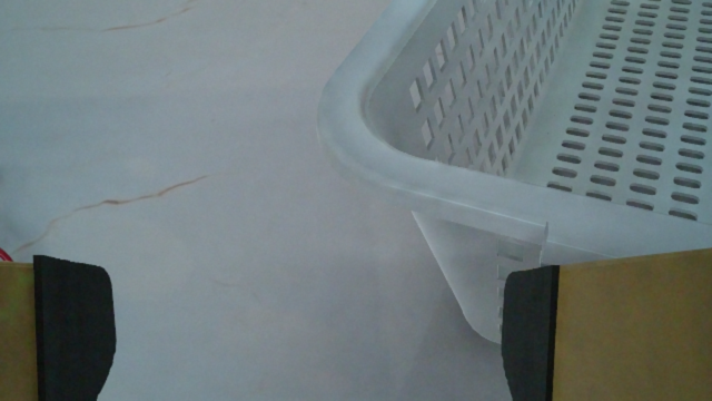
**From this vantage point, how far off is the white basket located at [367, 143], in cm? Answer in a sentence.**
The camera is separated from the white basket located at [367, 143] by 13.9 cm.

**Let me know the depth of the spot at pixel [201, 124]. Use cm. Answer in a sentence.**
The spot at pixel [201, 124] is at a depth of 33.0 cm.

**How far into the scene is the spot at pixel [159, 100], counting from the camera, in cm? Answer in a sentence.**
The range from the camera to the spot at pixel [159, 100] is 34.9 cm.

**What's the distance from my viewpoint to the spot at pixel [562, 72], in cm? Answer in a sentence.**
The distance between the lens and the spot at pixel [562, 72] is 31.9 cm.

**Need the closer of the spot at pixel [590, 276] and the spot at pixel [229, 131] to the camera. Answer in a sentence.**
From the camera's viewpoint, the closer of the spot at pixel [590, 276] and the spot at pixel [229, 131] is the spot at pixel [590, 276].

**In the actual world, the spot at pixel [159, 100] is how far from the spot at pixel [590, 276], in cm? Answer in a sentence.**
The distance of the spot at pixel [159, 100] from the spot at pixel [590, 276] is about 32.4 cm.

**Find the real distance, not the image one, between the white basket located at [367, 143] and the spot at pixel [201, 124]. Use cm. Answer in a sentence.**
Going straight from the white basket located at [367, 143] to the spot at pixel [201, 124] covers 21.0 cm.

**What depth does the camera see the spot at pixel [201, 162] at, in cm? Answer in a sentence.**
The z-distance from the camera to the spot at pixel [201, 162] is 30.8 cm.

